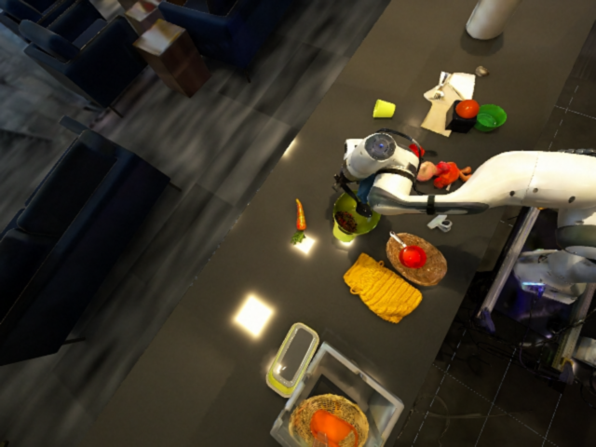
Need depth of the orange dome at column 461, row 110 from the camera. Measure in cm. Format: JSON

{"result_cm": 95}

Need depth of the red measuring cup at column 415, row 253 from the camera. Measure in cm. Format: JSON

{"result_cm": 90}

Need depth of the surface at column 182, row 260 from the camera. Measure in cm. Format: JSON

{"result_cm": 203}

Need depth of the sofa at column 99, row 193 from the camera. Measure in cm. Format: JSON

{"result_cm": 157}

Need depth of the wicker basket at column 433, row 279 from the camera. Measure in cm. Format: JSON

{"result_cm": 84}

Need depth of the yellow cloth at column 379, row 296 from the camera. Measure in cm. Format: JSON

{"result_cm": 87}

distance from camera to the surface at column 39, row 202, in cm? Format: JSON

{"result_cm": 142}

